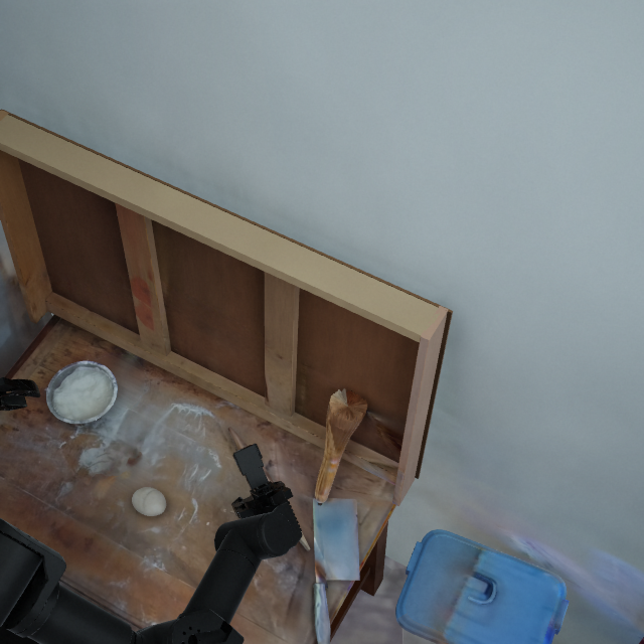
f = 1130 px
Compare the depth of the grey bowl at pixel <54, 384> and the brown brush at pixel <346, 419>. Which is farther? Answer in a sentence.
Between the grey bowl at pixel <54, 384> and the brown brush at pixel <346, 419>, the greater distance from the camera belongs to the grey bowl.
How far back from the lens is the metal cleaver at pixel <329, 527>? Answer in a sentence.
From the lens, the metal cleaver at pixel <329, 527> is about 230 cm away.
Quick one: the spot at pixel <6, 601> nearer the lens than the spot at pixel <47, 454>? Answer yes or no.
yes
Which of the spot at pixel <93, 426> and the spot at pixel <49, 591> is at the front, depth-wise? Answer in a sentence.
Out of the spot at pixel <93, 426> and the spot at pixel <49, 591>, closest to the camera is the spot at pixel <49, 591>.
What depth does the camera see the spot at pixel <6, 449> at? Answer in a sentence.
From the lens, the spot at pixel <6, 449> is about 240 cm away.
